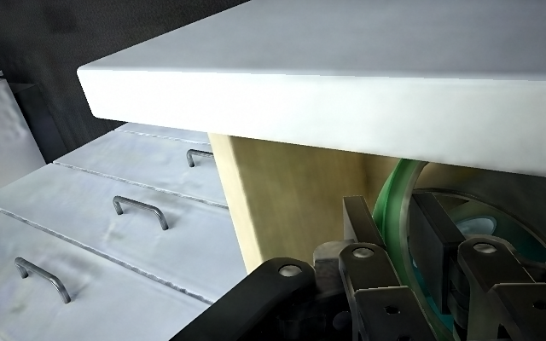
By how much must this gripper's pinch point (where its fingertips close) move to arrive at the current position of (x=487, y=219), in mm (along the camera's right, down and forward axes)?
(44, 2, 28)

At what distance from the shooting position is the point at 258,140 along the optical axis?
0.190 meters

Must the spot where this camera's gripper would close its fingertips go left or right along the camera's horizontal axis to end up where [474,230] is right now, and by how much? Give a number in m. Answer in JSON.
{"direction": "right", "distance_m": 0.043}

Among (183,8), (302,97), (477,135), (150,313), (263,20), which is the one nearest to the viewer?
(477,135)

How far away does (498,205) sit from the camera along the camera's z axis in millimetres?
162

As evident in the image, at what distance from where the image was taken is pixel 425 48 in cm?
11.1

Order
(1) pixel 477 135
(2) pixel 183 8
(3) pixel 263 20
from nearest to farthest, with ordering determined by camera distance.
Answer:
(1) pixel 477 135 < (3) pixel 263 20 < (2) pixel 183 8

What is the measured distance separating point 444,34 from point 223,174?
100mm

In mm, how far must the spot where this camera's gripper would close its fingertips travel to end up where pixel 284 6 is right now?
93

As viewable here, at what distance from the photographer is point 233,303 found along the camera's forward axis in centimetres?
10.8

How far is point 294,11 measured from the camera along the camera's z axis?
18.4 cm

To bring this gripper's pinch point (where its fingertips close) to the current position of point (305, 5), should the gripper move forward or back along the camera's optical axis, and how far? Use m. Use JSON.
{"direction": "forward", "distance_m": 0.021}

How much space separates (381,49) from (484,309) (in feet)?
0.201

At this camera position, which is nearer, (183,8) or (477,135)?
(477,135)

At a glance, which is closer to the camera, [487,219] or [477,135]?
[477,135]

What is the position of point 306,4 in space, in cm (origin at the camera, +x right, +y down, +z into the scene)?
(1.3, -6.2, 19.2)

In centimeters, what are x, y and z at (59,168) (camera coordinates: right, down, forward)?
(-38.7, -0.4, 92.5)

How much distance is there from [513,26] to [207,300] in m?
0.449

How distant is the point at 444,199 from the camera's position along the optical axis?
0.233 metres

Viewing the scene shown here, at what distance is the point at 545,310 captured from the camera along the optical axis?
0.092 meters

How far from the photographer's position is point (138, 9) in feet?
4.817

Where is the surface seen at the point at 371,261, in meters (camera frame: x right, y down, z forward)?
(0.023, 0.021, 0.119)

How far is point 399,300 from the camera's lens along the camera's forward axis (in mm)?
97

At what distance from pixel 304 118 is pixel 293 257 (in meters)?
0.110

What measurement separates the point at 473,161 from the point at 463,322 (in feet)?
0.164

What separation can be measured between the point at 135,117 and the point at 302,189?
0.081 m

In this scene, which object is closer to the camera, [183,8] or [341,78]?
[341,78]
